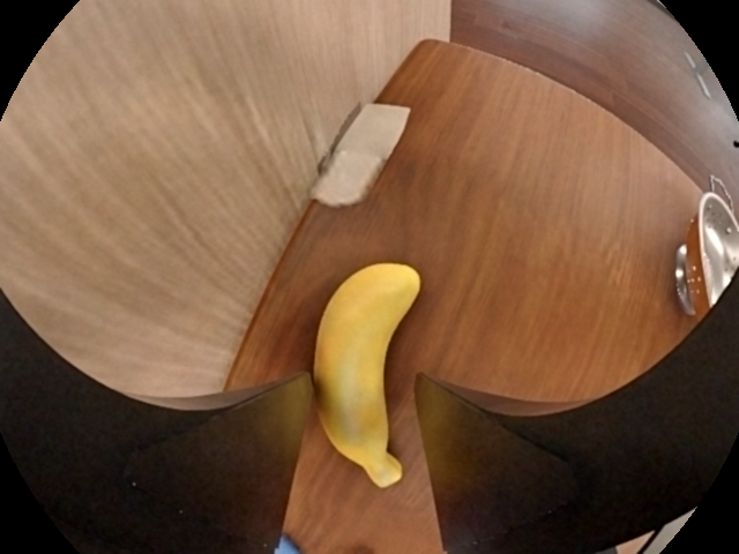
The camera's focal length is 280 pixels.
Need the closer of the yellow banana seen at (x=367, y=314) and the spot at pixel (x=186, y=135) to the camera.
The spot at pixel (x=186, y=135) is nearer the lens.
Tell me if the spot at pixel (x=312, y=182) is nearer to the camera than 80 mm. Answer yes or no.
No
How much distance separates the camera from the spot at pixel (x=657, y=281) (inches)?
I'd estimate 4.0 in.
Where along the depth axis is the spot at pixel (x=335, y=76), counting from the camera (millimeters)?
Depth: 110 mm.
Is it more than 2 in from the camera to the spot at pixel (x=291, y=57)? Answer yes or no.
Yes
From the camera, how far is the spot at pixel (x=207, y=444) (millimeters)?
Somewhere near 34 mm.
